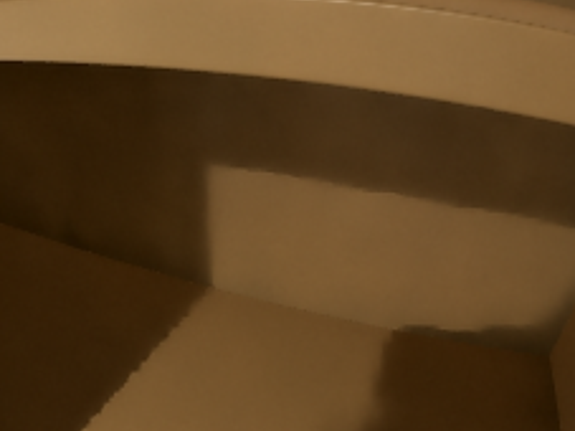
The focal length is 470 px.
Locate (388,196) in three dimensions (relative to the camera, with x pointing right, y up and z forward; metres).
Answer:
(0.088, 0.016, 0.406)

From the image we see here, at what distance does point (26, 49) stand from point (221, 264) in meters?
0.411

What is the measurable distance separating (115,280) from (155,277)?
47mm

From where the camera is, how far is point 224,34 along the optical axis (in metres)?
0.082

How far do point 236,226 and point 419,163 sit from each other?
0.188m

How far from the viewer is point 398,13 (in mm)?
73

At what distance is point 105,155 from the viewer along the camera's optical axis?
0.472 m

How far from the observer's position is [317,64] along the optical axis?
81 mm

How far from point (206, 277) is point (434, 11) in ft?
1.528

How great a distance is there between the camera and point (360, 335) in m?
0.463

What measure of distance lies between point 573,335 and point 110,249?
20.16 inches

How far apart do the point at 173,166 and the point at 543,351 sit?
16.82 inches

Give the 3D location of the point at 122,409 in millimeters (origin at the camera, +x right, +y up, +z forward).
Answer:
(-134, -166, 360)

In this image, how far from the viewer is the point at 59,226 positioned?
0.547 m

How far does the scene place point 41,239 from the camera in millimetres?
562

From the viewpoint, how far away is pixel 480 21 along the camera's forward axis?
6.9cm

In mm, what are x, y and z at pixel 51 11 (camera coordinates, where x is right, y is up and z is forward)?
(-52, 45, 89)

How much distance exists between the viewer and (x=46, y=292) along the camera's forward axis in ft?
1.557

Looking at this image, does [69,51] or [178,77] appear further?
[178,77]
